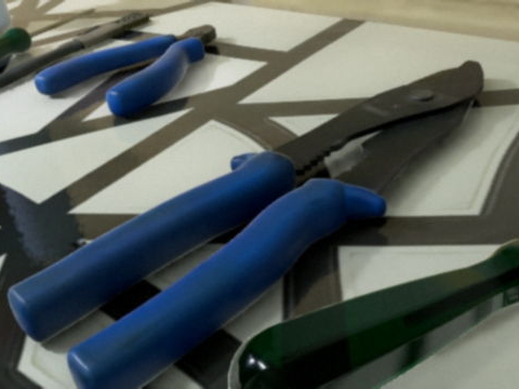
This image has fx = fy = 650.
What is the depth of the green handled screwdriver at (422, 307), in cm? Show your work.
Physical size ≈ 2.0 cm
Edge pixels: (413, 279), (438, 352)
Size in the image = √((438 − 413)² + (352 − 279)²) = 77 px
Distance from the camera = focal length × physical size ÷ size in the image = 650 × 2.0 ÷ 77 = 16.9 cm
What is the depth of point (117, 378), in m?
0.168
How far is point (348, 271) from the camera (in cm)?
21.3
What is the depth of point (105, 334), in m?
0.176
